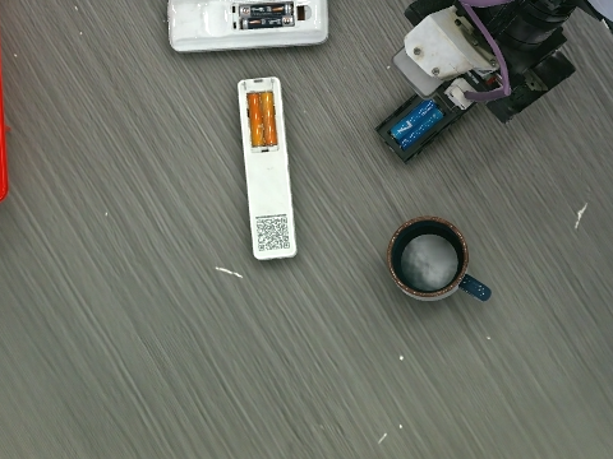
How far is the white remote control at (263, 204) from me, looking through this camera? Tell me briefly. Answer: 1.85 m or so.
Work out how far the blue battery at (402, 143) is from the dark blue mug at (411, 258). Tell me briefly. Answer: approx 0.09 m
please estimate depth for the dark blue mug at (411, 258)
Tell me briefly. Answer: Somewhere near 1.86 m.
From the camera, how far is the dark battery at (275, 21)? Tell me briefly. Answer: 1.86 m or so.
Measure the straight-line distance from the white remote control at (263, 204) to the dark battery at (275, 21). Tell me briefly. Answer: Approximately 0.15 m.
